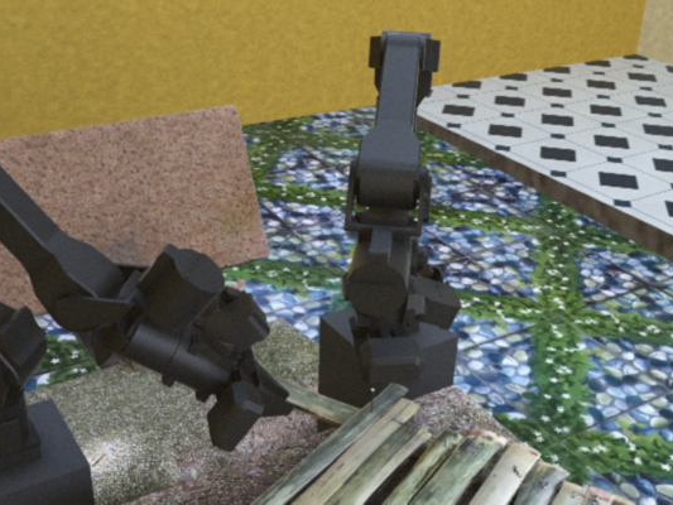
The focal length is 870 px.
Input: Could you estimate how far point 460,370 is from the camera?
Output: 215.8 cm.
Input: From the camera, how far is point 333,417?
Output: 102.3 cm.
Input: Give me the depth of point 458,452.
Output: 95.3 cm.
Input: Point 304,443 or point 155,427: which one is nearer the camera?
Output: Point 304,443.
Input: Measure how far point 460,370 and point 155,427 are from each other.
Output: 101.5 cm.
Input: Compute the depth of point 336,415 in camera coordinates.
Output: 102.4 cm.
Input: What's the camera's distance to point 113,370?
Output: 149.4 cm.
